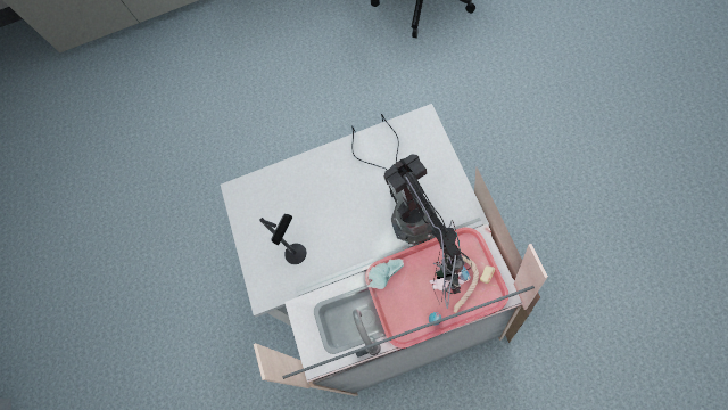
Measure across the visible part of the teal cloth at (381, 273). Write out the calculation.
True size ≈ 12.1 cm
Opposite edges: (370, 286), (394, 259)
Size in the image = √((394 − 370)² + (286 − 259)²) = 36 px
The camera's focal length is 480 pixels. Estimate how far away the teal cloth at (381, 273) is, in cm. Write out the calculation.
Depth = focal length × true size / size in the image = 480 × 12.1 / 36 = 161.3 cm
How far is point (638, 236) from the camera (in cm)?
229.2
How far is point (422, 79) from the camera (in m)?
2.74
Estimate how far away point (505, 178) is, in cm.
247.3
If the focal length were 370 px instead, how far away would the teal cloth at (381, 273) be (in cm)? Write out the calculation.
Depth = focal length × true size / size in the image = 370 × 12.1 / 36 = 124.4 cm
